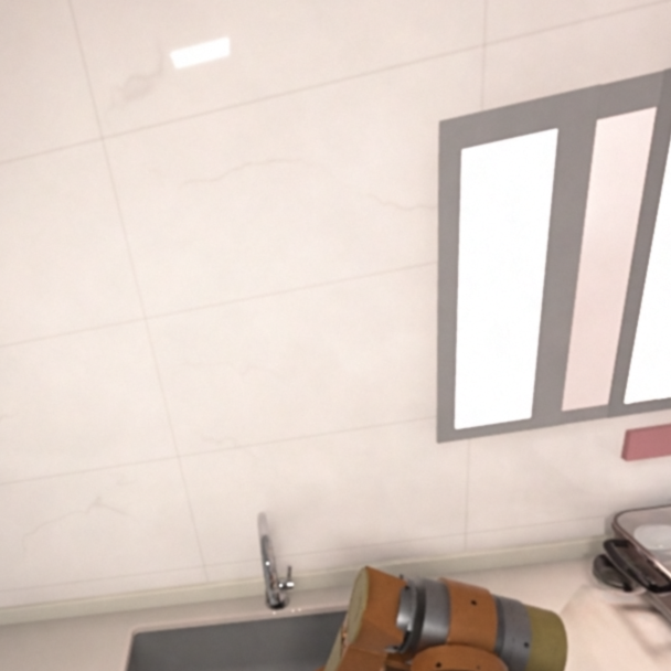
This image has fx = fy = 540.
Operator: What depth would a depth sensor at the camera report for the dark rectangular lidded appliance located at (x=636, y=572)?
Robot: ~109.4 cm.
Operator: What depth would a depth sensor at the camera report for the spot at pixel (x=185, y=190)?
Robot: ~98.3 cm.
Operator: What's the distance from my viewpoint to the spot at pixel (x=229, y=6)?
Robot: ~94.1 cm.
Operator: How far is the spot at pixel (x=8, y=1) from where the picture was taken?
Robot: ~86.9 cm.
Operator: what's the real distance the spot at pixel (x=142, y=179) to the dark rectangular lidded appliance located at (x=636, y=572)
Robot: ~112.8 cm.
